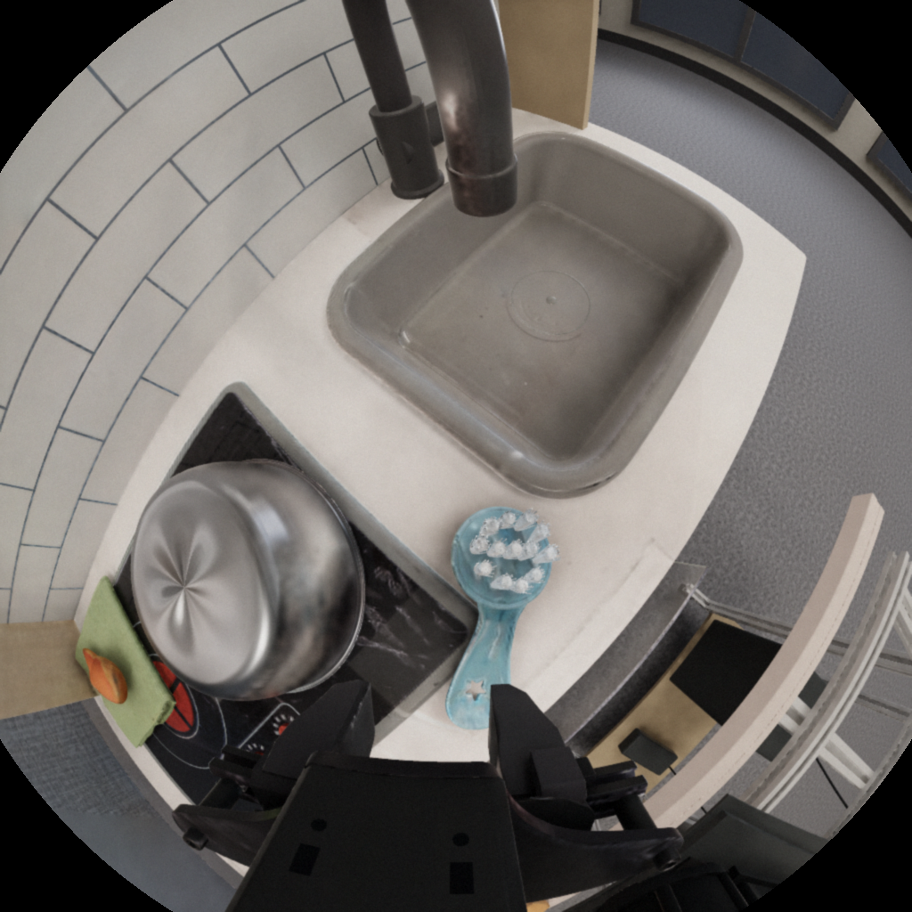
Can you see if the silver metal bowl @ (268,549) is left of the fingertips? yes
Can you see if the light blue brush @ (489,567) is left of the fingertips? no
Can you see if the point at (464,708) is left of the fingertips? no
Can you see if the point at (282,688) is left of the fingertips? yes
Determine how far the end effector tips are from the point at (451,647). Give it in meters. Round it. 0.05
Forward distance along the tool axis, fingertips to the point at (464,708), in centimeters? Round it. 4
